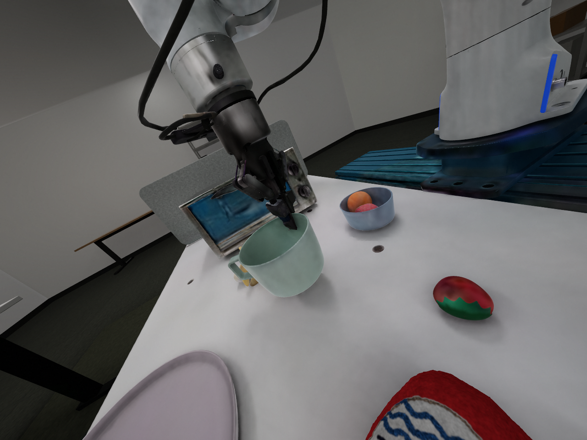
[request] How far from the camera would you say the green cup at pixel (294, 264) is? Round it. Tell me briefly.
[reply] Around 23 cm.
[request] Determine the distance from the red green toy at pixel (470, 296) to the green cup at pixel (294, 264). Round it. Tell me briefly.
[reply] About 19 cm apart.
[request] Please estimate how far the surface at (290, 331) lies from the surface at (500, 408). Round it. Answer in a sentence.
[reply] I get 21 cm.
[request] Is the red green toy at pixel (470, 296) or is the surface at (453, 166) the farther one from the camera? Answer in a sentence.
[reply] The surface at (453, 166) is the farther one.
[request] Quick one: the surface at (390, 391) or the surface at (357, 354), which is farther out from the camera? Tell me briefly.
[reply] Probably the surface at (357, 354).
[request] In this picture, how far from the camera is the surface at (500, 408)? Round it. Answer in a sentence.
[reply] That's 11 cm.
